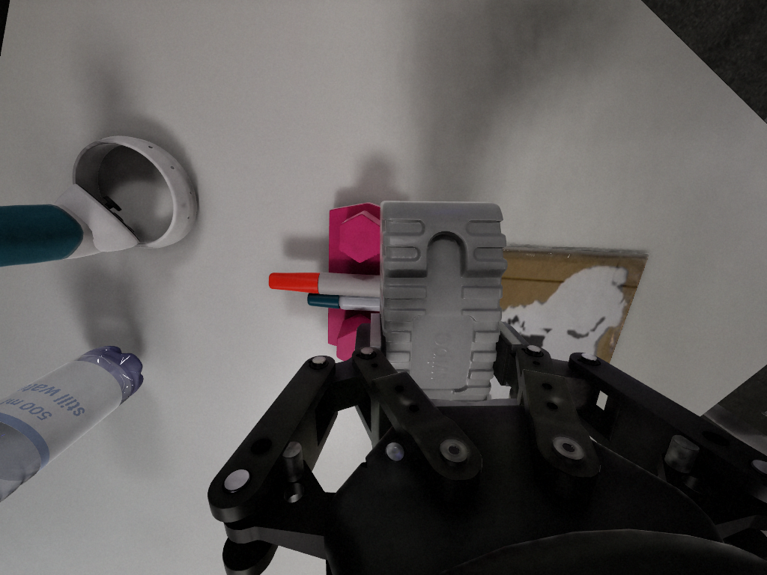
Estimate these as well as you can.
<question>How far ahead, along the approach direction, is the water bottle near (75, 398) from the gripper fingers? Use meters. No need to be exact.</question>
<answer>Approximately 0.06 meters.</answer>
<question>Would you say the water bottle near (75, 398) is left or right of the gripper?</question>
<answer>Left.</answer>
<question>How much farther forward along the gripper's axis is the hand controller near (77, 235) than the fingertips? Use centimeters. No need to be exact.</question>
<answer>Approximately 6 centimeters.</answer>
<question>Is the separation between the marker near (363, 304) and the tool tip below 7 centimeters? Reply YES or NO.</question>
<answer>NO.</answer>
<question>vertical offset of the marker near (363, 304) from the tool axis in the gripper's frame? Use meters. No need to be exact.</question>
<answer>0.02 meters down.</answer>
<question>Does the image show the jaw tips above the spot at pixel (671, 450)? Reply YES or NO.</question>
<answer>YES.</answer>
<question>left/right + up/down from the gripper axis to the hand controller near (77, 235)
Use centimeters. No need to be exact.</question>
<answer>24 centimeters left, then 4 centimeters up.</answer>
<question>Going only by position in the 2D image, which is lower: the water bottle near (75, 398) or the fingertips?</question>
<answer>The water bottle near (75, 398).</answer>
